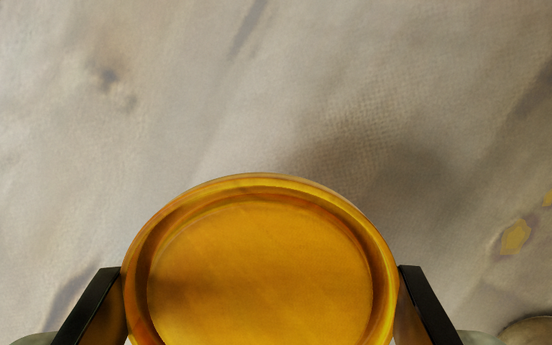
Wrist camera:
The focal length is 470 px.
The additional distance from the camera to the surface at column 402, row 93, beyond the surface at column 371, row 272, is forty-three millimetres.
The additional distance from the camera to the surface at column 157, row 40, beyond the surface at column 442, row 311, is sixty-one millimetres.
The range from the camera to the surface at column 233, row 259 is one hundred thirty-one millimetres.
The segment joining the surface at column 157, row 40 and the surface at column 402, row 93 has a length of ninety-six millimetres.
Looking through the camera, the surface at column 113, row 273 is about one hundred twenty-nine millimetres away.
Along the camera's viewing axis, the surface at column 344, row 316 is one hundred thirty-eight millimetres out.
